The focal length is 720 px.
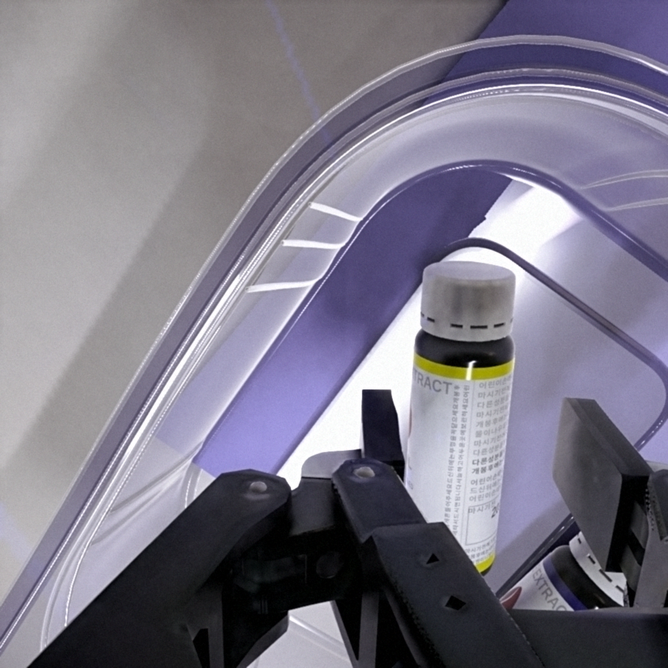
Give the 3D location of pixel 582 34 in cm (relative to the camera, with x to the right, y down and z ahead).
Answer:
(5.5, -6.7, 16.0)

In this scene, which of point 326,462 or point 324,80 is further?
point 324,80

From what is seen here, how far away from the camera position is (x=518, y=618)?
0.097 m

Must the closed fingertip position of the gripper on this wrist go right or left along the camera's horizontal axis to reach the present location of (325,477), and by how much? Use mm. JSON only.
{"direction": "left", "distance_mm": 34}

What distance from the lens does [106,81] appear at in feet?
0.548

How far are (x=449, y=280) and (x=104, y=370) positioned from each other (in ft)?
0.311

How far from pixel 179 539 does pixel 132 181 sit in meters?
0.100

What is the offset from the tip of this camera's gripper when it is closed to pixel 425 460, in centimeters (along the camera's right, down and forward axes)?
(-1.1, 0.7, -0.1)

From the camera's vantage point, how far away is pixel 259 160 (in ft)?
0.565

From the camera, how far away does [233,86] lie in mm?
167

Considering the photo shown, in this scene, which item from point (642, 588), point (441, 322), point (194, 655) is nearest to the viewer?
point (194, 655)

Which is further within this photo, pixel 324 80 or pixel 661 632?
pixel 324 80

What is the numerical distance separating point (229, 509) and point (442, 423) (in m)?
0.067

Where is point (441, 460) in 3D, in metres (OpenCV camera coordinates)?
(0.025, 0.030, 0.167)

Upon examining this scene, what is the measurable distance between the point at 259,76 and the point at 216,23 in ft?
0.048

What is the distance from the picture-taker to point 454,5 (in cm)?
16.1

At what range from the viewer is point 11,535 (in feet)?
0.680

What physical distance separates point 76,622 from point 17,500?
13.0 centimetres

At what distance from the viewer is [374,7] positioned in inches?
6.34

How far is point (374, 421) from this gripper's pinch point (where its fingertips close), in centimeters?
3.4

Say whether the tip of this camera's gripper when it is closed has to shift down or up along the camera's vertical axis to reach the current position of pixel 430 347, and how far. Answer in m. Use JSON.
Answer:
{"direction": "up", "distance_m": 0.020}

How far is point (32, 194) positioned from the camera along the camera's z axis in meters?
0.176

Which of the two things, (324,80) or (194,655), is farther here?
(324,80)

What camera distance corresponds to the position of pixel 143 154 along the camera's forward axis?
0.565 feet

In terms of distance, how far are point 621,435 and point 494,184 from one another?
6.4cm

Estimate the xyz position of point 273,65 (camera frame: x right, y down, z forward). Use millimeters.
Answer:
(-14, -62, 165)

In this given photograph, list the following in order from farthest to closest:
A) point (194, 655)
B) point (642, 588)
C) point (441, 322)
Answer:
point (441, 322) > point (642, 588) > point (194, 655)
